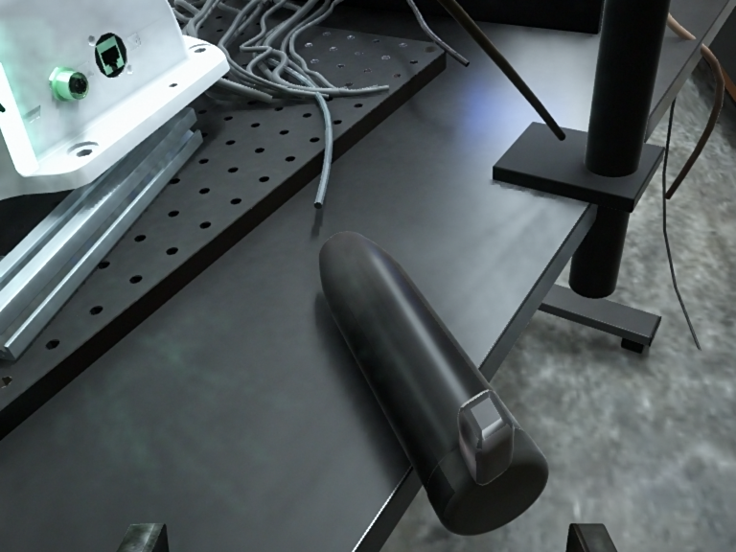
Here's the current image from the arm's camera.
Estimate depth: the black cylinder at (484,492).
A: 304 mm
B: 446 mm
C: 207 mm
Answer: C
What's the camera's distance to point (379,398)?
A: 249 mm
B: 136 mm
C: 453 mm
Answer: A
how far away is point (102,492) from the camera in this shot
A: 257 mm
B: 118 mm
Answer: A
